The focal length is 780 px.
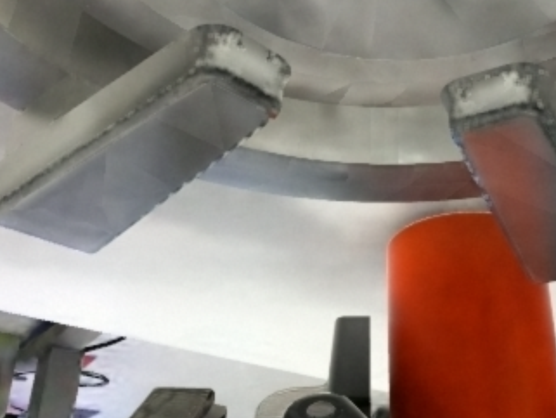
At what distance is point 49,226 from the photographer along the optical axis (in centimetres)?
11.2

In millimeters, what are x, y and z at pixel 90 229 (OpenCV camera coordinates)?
(-26, 3, 113)

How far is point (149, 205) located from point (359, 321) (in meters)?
0.065

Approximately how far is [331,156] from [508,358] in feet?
0.174

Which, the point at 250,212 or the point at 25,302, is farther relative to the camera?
the point at 25,302

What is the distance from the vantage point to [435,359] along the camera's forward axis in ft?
0.475

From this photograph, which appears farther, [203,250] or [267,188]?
[203,250]

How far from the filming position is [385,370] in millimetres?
262

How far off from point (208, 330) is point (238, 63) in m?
0.154

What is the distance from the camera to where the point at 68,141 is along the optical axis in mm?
100

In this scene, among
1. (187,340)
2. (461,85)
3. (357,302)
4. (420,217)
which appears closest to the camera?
(461,85)

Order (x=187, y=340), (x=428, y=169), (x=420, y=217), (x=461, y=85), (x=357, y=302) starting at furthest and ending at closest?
(x=187, y=340)
(x=357, y=302)
(x=420, y=217)
(x=428, y=169)
(x=461, y=85)

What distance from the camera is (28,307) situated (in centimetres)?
21.8

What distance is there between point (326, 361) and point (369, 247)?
0.089 meters

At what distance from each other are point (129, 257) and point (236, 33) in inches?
4.28

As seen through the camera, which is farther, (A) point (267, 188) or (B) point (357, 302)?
(B) point (357, 302)

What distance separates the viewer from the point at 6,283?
20.3cm

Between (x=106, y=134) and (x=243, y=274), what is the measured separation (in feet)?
0.336

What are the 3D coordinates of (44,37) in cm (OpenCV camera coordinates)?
(-3.0, -2.2, 10.3)

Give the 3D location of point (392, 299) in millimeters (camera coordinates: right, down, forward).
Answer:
(24, 19, 161)

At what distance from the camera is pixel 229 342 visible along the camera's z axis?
0.785 ft

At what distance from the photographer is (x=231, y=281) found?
19.7cm

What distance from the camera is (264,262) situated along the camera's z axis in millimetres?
185
